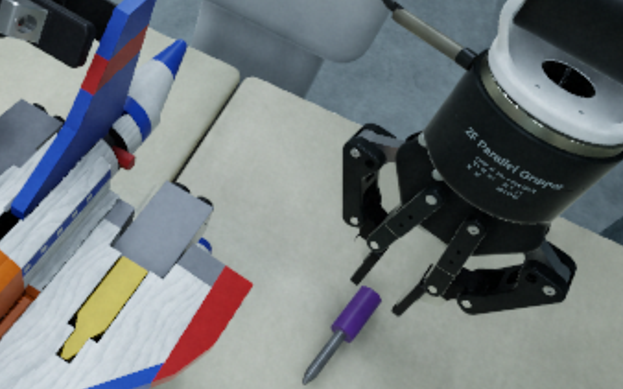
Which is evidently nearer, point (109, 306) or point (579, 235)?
point (109, 306)

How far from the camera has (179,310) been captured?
303 millimetres

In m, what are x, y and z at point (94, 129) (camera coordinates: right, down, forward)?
(-0.111, -0.033, 0.294)

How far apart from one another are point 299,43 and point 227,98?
173mm

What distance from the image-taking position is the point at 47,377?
261mm

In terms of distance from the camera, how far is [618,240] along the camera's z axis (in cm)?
114.1

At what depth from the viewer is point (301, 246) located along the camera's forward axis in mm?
472

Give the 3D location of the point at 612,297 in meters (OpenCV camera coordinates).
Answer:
(0.233, 0.081, 0.539)

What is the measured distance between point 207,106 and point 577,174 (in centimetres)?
32.2

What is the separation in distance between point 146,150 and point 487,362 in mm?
298

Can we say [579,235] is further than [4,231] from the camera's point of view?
Yes

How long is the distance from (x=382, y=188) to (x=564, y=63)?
9.72 inches

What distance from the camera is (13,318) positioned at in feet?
0.878

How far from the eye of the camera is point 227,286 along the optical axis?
32.1 centimetres

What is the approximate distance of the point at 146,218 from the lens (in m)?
0.329

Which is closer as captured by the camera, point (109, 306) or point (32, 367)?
point (32, 367)

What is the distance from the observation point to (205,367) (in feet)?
1.303
